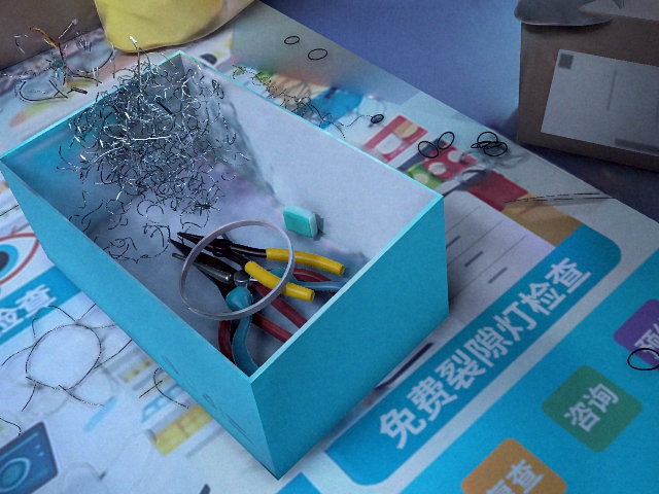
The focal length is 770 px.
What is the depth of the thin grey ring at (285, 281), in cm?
54.5
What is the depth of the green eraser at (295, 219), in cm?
59.4
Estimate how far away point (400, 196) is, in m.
0.496
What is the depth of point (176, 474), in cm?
48.0
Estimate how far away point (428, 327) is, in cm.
51.8
